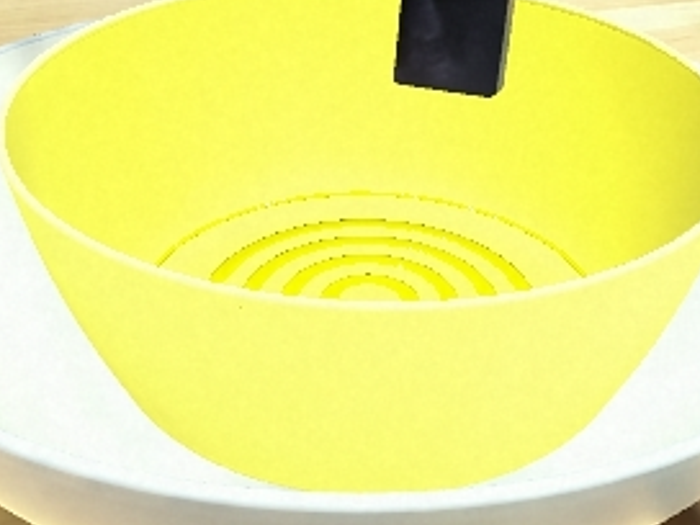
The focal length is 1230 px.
> What's nearer the camera in this picture, the yellow bowl at (315,325) or the point at (662,443)?
Options: the point at (662,443) | the yellow bowl at (315,325)
the yellow bowl at (315,325)
> What's nearer the camera in this picture, the point at (698,361) or the point at (129,510)?
Options: the point at (129,510) | the point at (698,361)
the point at (129,510)
> What's nearer the camera in this picture, the point at (474,24) or the point at (45,503)?
Options: the point at (474,24) | the point at (45,503)
the point at (45,503)
> For this image, determine the depth of the point at (101,515).
Options: 8.5cm | 14.8cm
14.8cm
> Tell me the distance between the yellow bowl at (315,325) and the point at (101,515).
Options: 14.0cm | 6.9cm | 3.4cm | 28.4cm
3.4cm
> Distance of the point at (27,443) from camera < 30cm?
Options: No | Yes
Yes
> Distance, the point at (662,443) to the point at (27,443)?
Options: 18.5cm | 11.2cm
11.2cm
